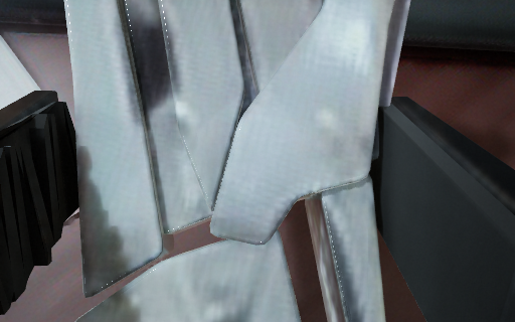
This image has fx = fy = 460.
Question: Estimate the left/right move needed to align the gripper with the spot at (458, 14).
Answer: Right: 0.096 m.

Question: How much distance separates the camera from the spot at (9, 46)?
Answer: 0.195 m.

Question: In camera terms, does the TCP go up or down to point at the spot at (458, 14)?
Answer: Up.

Question: How far left/right must the TCP travel to sit in line with the spot at (9, 46)?
Answer: Left: 0.093 m.

